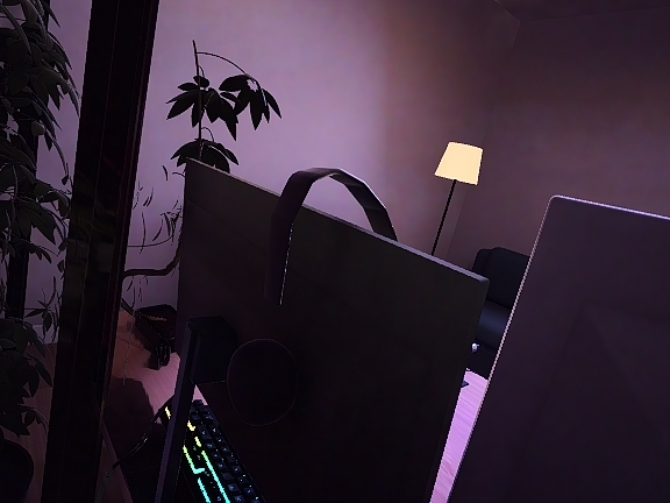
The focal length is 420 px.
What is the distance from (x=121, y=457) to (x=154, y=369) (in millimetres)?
235

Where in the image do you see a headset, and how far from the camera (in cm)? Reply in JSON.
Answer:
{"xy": [258, 403], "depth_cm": 32.8}

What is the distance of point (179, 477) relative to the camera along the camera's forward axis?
22.18 inches

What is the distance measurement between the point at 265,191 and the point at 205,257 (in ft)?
0.504

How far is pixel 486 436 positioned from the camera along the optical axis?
10.05 inches

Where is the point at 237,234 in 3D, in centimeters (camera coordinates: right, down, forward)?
(-11.9, -2.0, 50.4)

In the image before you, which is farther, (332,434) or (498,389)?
(332,434)

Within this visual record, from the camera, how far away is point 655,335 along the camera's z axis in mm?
204

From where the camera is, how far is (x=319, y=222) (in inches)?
14.59

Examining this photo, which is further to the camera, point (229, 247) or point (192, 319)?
point (229, 247)

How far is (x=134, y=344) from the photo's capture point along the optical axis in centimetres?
86.3

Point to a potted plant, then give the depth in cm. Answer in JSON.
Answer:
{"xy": [225, 108], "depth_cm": 85.7}

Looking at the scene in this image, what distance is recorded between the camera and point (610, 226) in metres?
0.204

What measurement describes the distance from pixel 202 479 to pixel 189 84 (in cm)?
70.8

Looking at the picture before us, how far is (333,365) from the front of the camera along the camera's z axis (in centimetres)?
33.2

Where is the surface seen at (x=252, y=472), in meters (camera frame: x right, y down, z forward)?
(-0.088, 0.234, 0.439)

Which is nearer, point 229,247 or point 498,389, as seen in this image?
point 498,389

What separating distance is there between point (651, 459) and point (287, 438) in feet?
0.877

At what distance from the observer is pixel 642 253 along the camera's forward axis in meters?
0.201
